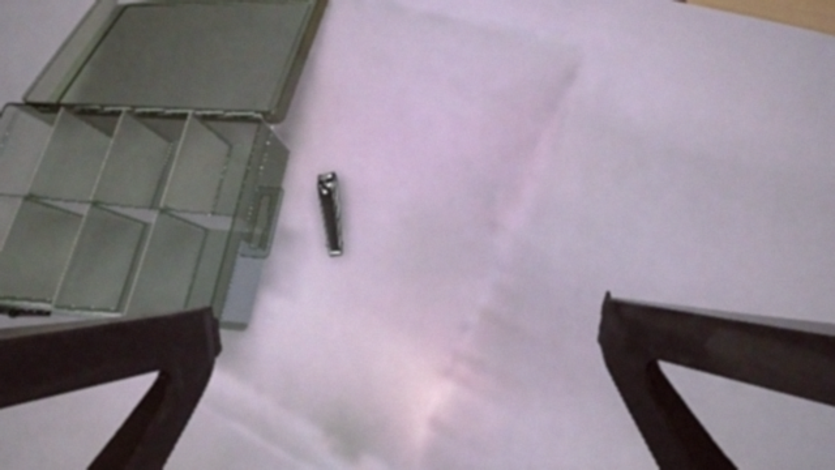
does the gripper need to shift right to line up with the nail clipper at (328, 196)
nope
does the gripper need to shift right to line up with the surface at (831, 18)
yep
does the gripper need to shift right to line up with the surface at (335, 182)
nope
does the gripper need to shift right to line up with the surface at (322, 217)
nope
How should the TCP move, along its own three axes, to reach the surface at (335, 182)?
Move 0.052 meters to the left, 0.011 meters up and 0.170 meters forward.
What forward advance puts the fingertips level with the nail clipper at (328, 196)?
0.155 meters ahead.
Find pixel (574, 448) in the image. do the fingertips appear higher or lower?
The fingertips are higher in the image.
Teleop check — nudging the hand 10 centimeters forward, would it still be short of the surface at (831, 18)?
yep
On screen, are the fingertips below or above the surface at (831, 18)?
The fingertips appear below the surface at (831, 18) in the picture.
